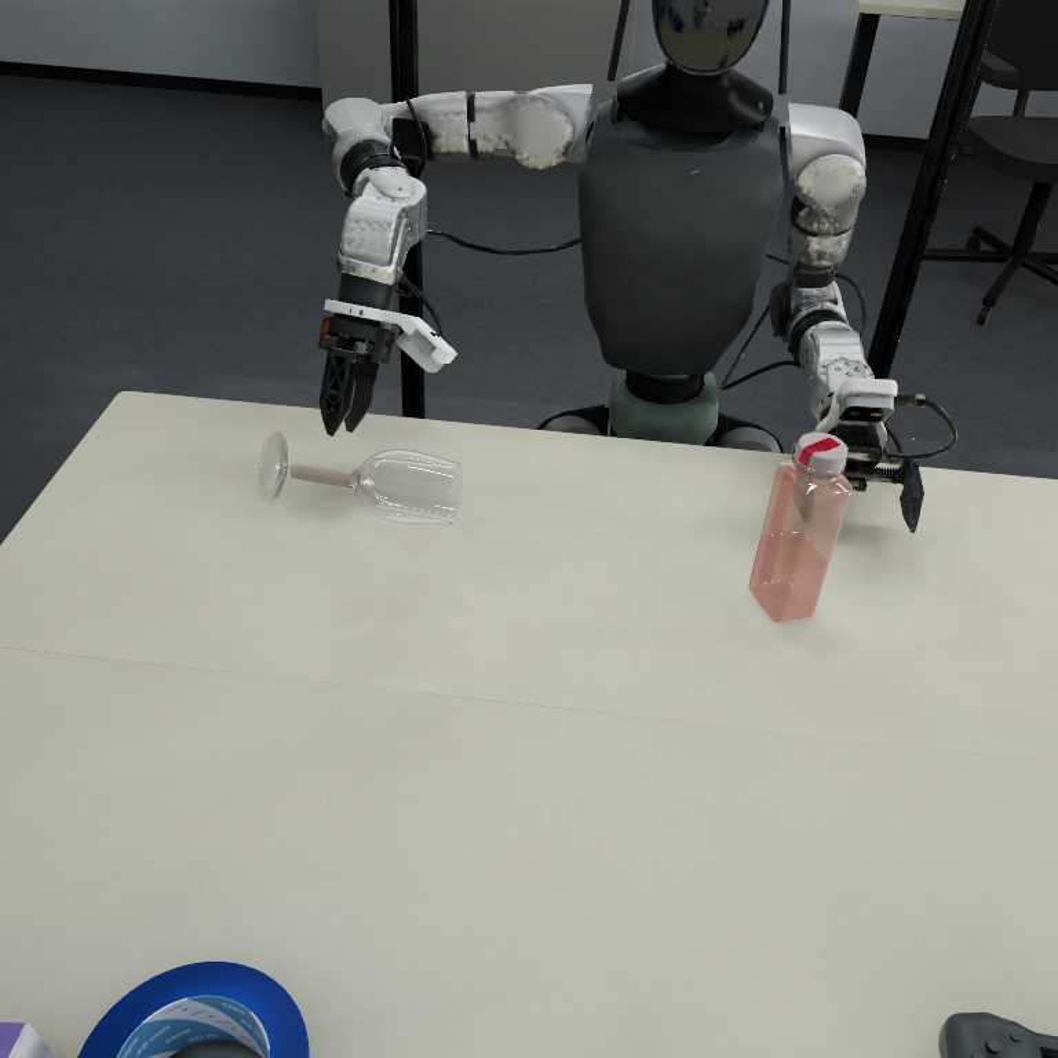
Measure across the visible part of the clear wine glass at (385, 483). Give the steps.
True span ≈ 18.8 cm
Edges: (259, 466), (461, 494)
Apparent span = √((461 - 259)² + (494 - 466)²) = 204 px
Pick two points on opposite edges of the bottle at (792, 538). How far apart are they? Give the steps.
True span ≈ 6.2 cm
Edges: (762, 531), (833, 549)
Apparent span = √((833 - 762)² + (549 - 531)²) = 73 px
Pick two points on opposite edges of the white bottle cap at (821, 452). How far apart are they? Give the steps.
True span ≈ 3.8 cm
Edges: (796, 446), (845, 458)
Apparent span = √((845 - 796)² + (458 - 446)²) = 50 px
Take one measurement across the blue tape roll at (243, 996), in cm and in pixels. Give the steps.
True span ≈ 10.0 cm
Edges: (110, 1009), (298, 1009)
Apparent span = 298 - 110 = 188 px
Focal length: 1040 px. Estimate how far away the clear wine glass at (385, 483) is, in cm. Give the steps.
Distance = focal length · true span / apparent span = 1040 · 18.8 / 204 = 95.8 cm
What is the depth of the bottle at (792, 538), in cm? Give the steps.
Distance = focal length · true span / apparent span = 1040 · 6.2 / 73 = 88.3 cm
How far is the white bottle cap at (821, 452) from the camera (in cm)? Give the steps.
Distance = focal length · true span / apparent span = 1040 · 3.8 / 50 = 79.0 cm
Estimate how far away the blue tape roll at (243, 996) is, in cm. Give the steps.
Distance = focal length · true span / apparent span = 1040 · 10.0 / 188 = 55.3 cm
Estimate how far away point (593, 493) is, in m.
1.03
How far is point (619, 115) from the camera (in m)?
1.03
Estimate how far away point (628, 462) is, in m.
1.07
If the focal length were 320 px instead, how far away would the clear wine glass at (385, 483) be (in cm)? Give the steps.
Distance = focal length · true span / apparent span = 320 · 18.8 / 204 = 29.5 cm
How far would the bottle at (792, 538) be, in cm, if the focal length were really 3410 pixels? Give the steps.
Distance = focal length · true span / apparent span = 3410 · 6.2 / 73 = 289.6 cm
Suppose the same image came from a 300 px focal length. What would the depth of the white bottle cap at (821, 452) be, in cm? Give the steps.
Distance = focal length · true span / apparent span = 300 · 3.8 / 50 = 22.8 cm
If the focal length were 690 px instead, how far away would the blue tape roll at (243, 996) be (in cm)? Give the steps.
Distance = focal length · true span / apparent span = 690 · 10.0 / 188 = 36.7 cm
